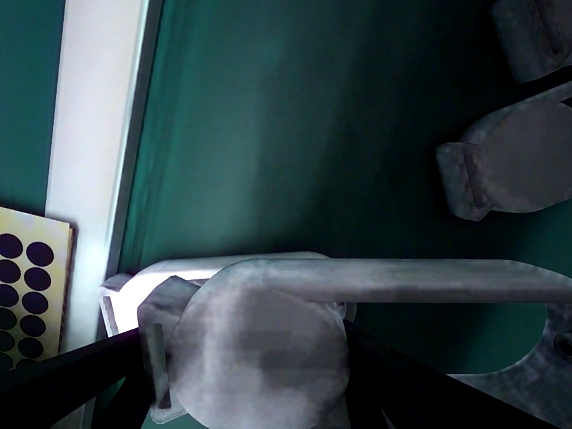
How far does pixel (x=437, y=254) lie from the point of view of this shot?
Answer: Around 145 mm.
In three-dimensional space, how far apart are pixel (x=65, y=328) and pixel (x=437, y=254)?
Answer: Around 234 mm.
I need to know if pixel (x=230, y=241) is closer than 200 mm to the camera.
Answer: Yes.
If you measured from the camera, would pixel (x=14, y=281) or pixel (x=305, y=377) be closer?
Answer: Pixel (x=305, y=377).
